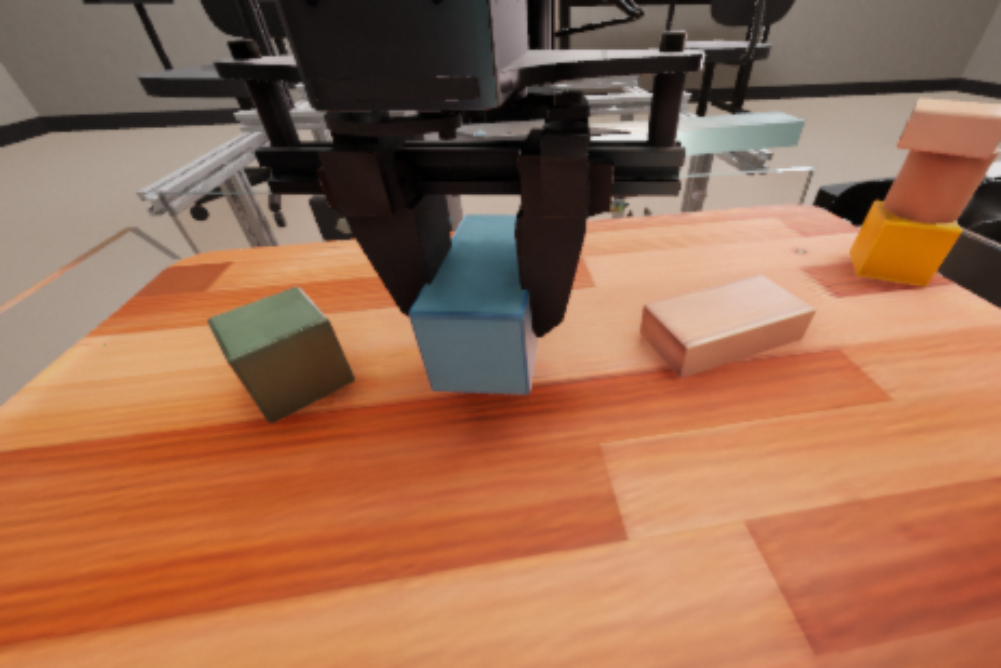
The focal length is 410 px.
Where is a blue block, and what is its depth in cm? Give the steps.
Pixel: (481, 308)
Edges: (413, 304), (529, 304)
Size in the image = 529 - 413 = 116 px
Actual size ≈ 2.9 cm
Depth = focal length * actual size / size in the image = 410 * 2.9 / 116 = 10.2 cm
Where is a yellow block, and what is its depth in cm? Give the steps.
Pixel: (885, 245)
Edges: (895, 280), (911, 220)
Size in the image = sqrt((911 - 895)^2 + (280 - 220)^2) = 62 px
Actual size ≈ 2.9 cm
Depth = focal length * actual size / size in the image = 410 * 2.9 / 62 = 19.2 cm
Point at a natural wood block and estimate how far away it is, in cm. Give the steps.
Pixel: (740, 318)
Edges: (650, 344), (805, 304)
Size in the image = sqrt((805 - 650)^2 + (344 - 304)^2) = 160 px
Actual size ≈ 6.2 cm
Depth = focal length * actual size / size in the image = 410 * 6.2 / 160 = 15.9 cm
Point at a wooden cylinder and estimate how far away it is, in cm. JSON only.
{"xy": [941, 178], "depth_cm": 17.3}
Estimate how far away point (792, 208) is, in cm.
27.5
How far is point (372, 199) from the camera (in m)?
0.092
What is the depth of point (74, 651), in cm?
8.9
